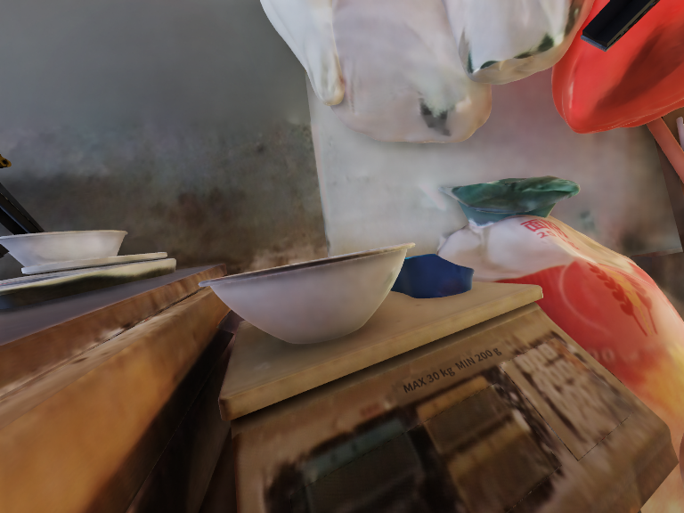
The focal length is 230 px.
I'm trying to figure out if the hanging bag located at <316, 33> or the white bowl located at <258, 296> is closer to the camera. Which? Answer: white bowl
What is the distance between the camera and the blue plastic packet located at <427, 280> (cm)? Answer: 27.3
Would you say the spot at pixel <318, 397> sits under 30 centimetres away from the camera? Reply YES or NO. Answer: YES.
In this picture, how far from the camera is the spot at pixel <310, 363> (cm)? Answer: 15.9
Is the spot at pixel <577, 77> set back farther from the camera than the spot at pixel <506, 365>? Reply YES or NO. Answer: YES.
